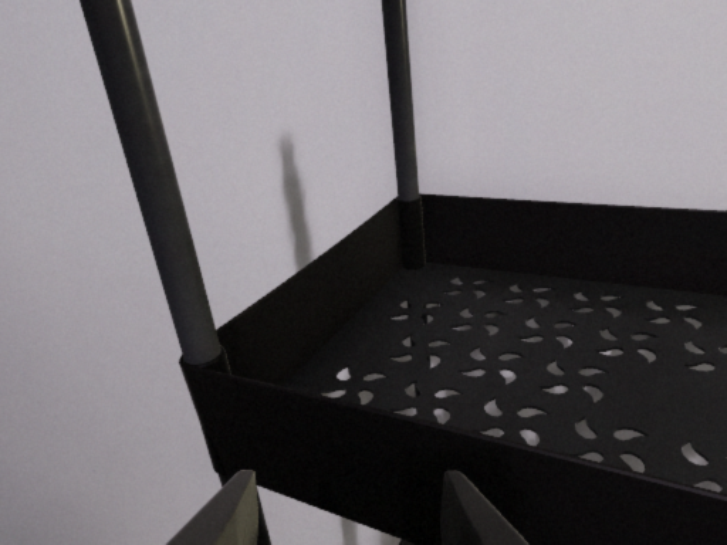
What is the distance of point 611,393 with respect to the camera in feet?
0.705

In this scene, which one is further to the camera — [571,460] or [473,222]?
[473,222]

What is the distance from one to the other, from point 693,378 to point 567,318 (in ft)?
0.204

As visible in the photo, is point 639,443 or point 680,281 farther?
point 680,281

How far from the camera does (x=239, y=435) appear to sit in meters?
0.188

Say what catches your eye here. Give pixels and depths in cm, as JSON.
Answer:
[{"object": "rod", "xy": [168, 236], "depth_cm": 16.5}]

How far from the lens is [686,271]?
0.900 feet

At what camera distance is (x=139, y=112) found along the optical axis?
151 mm

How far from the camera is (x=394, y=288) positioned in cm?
31.7

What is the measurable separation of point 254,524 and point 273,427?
0.074 metres

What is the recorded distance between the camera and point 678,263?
274 millimetres

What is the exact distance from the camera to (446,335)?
0.872ft

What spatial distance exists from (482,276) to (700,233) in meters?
0.110

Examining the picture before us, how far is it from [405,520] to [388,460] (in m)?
0.022

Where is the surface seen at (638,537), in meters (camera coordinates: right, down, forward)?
(0.064, 0.062, 0.129)

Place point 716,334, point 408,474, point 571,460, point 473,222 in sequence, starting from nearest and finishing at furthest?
1. point 571,460
2. point 408,474
3. point 716,334
4. point 473,222

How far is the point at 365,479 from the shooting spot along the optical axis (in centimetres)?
16.6

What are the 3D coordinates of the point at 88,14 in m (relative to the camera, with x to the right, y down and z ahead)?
(-0.070, -0.066, 0.141)
